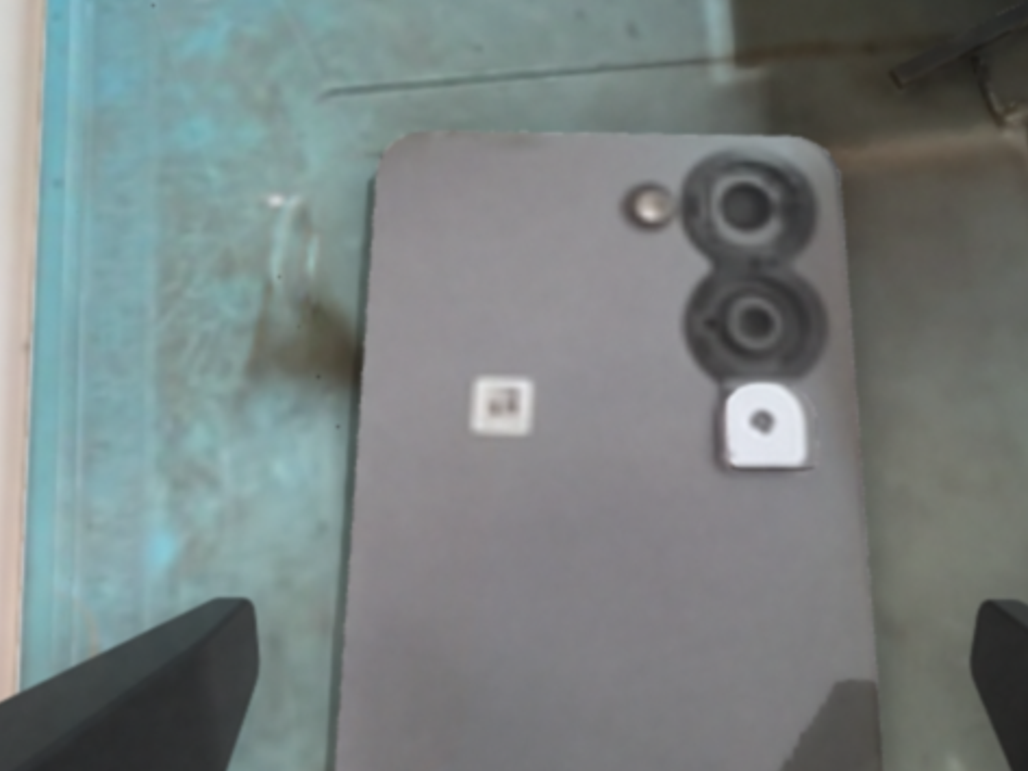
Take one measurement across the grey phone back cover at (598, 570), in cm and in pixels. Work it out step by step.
Real size: about 7.2 cm
Edge pixels: (349, 570), (869, 570)
Apparent size = 869 - 349 = 520 px
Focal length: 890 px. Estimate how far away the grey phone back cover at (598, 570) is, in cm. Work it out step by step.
Distance = focal length * real size / apparent size = 890 * 7.2 / 520 = 12.3 cm
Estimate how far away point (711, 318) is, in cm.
13.4
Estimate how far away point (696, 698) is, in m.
0.120
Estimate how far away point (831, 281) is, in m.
0.136
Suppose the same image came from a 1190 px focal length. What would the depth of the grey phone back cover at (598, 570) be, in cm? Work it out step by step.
Distance = focal length * real size / apparent size = 1190 * 7.2 / 520 = 16.5 cm
